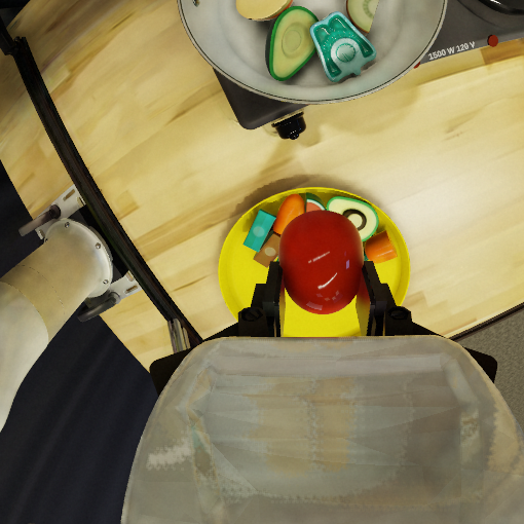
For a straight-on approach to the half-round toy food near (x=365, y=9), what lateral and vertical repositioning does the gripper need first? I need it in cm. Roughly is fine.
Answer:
Just 4 cm to the right and 17 cm up.
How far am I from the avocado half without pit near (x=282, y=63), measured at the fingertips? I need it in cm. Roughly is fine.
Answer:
I'd put it at 18 cm.
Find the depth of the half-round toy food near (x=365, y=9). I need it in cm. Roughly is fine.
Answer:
Somewhere near 22 cm.
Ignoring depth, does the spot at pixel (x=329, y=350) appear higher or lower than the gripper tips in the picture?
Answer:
In the picture, the spot at pixel (x=329, y=350) appears lower than the gripper tips.
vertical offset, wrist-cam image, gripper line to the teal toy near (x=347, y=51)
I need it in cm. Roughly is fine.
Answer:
14 cm up in the wrist view.
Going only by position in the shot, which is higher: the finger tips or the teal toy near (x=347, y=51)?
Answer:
In the shot, the teal toy near (x=347, y=51) appears higher than the finger tips.
